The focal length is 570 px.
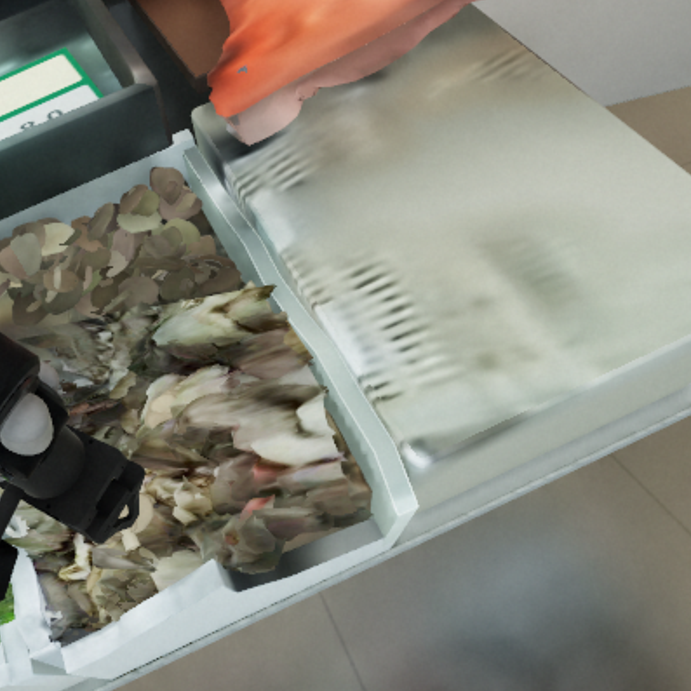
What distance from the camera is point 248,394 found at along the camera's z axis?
589mm

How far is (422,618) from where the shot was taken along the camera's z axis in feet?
4.281

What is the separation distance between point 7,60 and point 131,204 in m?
0.243

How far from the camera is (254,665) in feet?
4.044

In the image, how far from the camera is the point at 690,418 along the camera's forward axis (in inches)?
64.51

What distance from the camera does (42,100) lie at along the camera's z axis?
63.6 cm

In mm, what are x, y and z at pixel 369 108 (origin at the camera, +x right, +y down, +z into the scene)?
(19, -315, 814)

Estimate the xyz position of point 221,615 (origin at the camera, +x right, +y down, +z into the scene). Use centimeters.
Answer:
(-13.9, 29.8, 59.0)

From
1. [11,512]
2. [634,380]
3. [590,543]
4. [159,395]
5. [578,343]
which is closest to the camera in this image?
[11,512]

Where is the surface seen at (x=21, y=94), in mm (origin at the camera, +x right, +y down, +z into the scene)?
(-396, -306, 642)

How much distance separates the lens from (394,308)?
2.119ft

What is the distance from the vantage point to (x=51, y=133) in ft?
1.789

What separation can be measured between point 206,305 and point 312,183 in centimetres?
22.1

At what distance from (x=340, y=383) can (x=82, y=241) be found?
16.79 inches

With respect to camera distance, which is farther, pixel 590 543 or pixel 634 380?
pixel 590 543

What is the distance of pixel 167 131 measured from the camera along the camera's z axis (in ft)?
2.056

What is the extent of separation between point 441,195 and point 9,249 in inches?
22.28

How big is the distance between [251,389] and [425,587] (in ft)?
3.147

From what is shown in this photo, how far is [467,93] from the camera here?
0.828 metres

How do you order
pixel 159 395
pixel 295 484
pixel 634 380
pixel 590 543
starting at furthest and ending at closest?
pixel 590 543
pixel 634 380
pixel 159 395
pixel 295 484

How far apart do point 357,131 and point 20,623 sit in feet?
2.342

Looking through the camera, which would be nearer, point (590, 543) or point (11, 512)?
point (11, 512)
